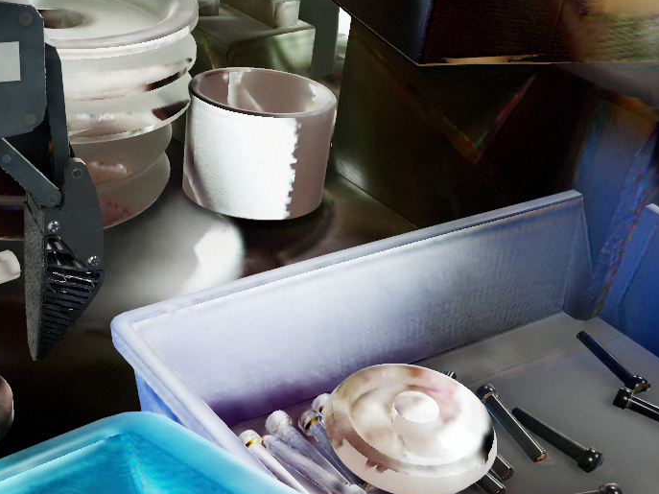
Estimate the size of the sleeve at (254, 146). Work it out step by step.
Physical size: about 9.4 cm
Opposite edges: (244, 218), (265, 69)
Apparent size = sqrt((265 - 244)^2 + (218 - 69)^2) = 150 px
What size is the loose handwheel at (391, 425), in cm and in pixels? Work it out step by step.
Physical size: about 7.3 cm
Opposite edges: (324, 409), (496, 452)
Apparent size = sqrt((496 - 324)^2 + (452 - 409)^2) = 177 px
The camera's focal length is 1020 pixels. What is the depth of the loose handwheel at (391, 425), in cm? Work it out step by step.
Distance = focal length * physical size / apparent size = 1020 * 7.3 / 177 = 42.1 cm
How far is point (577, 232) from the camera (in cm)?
52.8
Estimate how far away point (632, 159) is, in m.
0.489
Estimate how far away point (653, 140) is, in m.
0.482
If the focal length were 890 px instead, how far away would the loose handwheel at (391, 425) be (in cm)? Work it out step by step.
Distance = focal length * physical size / apparent size = 890 * 7.3 / 177 = 36.7 cm
